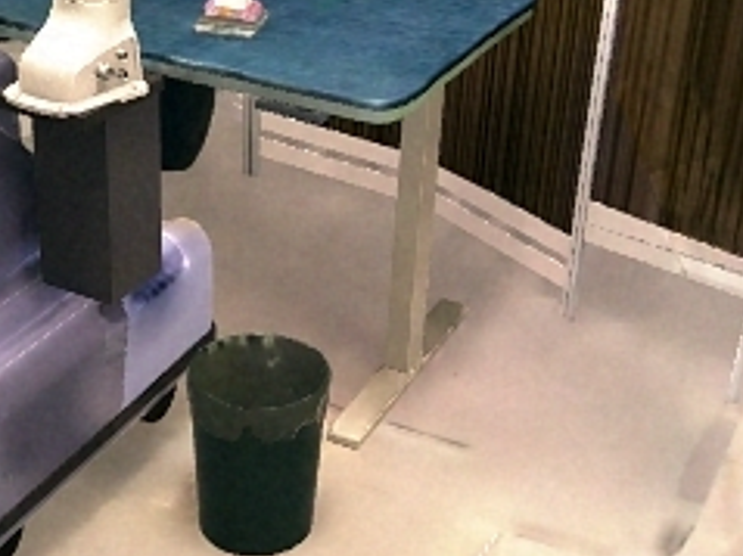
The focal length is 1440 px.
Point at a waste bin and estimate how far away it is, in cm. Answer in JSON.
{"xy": [256, 501], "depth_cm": 233.8}
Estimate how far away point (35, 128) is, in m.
2.220
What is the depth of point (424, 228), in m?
2.746
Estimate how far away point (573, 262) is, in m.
3.106
